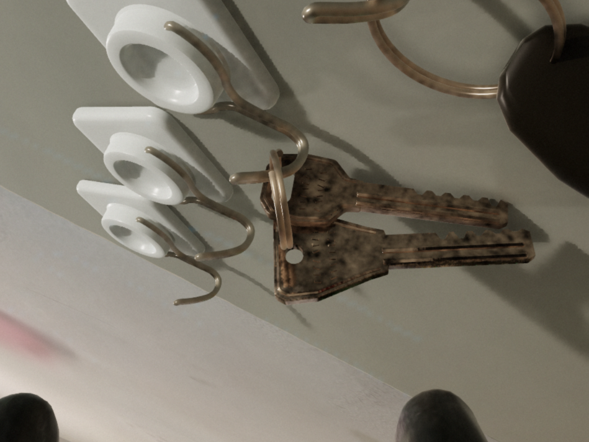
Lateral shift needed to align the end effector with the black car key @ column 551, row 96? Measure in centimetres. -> 4.9 centimetres to the right
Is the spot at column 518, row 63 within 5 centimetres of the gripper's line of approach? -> no
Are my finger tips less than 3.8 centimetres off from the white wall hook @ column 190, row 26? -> no
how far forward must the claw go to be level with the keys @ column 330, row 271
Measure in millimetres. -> 47 millimetres
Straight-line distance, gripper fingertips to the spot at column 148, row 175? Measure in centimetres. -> 12.2 centimetres
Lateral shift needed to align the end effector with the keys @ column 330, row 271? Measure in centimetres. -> 2.1 centimetres to the right
